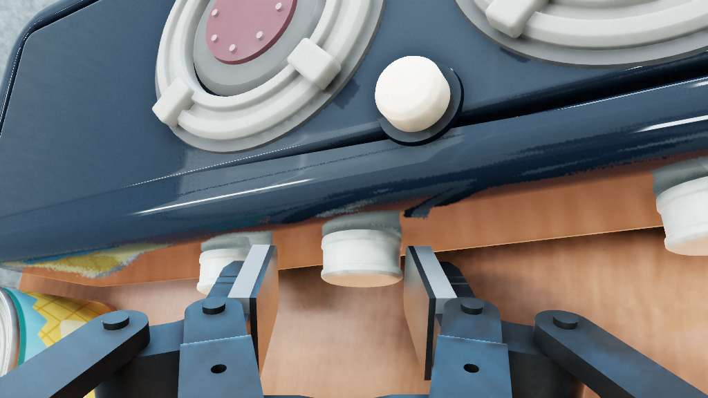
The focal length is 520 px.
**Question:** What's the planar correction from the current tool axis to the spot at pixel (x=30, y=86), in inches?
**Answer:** left 6 in and up 2 in

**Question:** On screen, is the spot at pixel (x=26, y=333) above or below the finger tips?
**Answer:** below

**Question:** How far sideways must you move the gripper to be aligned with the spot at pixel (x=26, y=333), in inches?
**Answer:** left 5 in

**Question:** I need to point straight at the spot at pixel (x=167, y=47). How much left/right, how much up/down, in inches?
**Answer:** left 2 in and up 3 in

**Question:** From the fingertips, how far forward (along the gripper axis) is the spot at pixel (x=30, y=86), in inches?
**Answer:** approximately 4 in

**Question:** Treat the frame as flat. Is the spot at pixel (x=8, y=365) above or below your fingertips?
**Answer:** below

